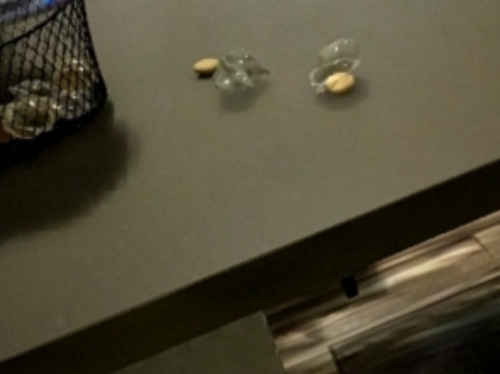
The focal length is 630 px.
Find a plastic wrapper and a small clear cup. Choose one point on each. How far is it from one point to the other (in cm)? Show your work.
Plastic wrapper: at (248, 71), depth ≈ 52.9 cm
Small clear cup: at (336, 61), depth ≈ 48.2 cm
Offset across the image ≈ 7.1 cm
Depth offset = 52.9 − 48.2 = 4.7 cm
Distance = √(offset across the image² + depth offset²) = √(7.1² + 4.7²) = 8.5 cm
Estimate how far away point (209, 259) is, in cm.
38.8
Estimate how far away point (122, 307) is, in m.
0.371
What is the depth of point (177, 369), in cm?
70.0
